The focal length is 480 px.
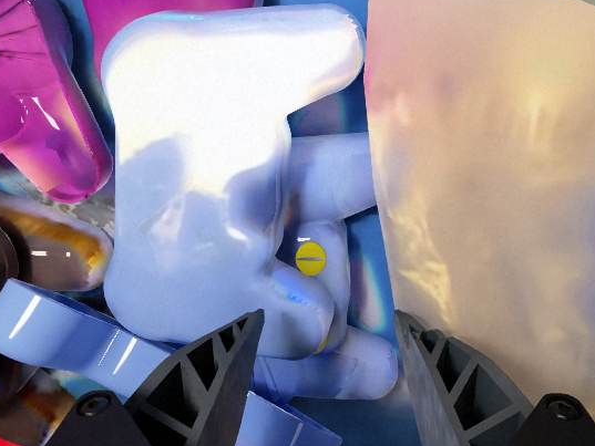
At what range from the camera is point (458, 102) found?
116 mm

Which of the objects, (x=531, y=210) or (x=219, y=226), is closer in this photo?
(x=531, y=210)

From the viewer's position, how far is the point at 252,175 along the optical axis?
15.4 centimetres

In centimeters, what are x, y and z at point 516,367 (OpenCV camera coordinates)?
(6.5, 4.3, 13.8)

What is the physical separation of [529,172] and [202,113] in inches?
3.71

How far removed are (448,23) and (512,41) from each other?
1.6cm

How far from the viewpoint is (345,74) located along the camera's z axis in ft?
0.466

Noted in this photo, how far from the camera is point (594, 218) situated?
0.118 m

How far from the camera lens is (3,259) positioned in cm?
18.1

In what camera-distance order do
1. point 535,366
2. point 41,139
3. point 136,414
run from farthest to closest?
1. point 41,139
2. point 535,366
3. point 136,414

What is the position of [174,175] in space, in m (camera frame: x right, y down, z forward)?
(-0.039, -0.015, 0.155)

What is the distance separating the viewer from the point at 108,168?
186 mm

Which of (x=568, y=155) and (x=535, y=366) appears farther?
(x=535, y=366)

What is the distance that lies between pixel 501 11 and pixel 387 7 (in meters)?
0.027

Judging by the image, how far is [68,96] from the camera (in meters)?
0.172

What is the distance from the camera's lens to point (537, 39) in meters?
0.108

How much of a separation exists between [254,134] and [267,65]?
21 mm
